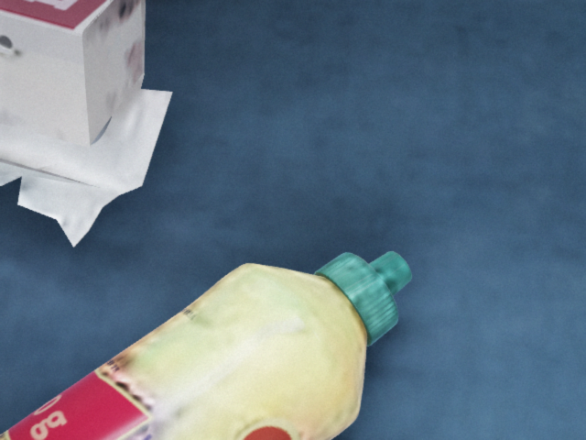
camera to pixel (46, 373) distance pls 305mm
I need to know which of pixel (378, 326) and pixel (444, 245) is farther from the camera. pixel (444, 245)
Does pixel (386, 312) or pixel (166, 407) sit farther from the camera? pixel (386, 312)
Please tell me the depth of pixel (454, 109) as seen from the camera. 359mm
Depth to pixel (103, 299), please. 318mm
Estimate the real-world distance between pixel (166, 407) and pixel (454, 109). 188mm
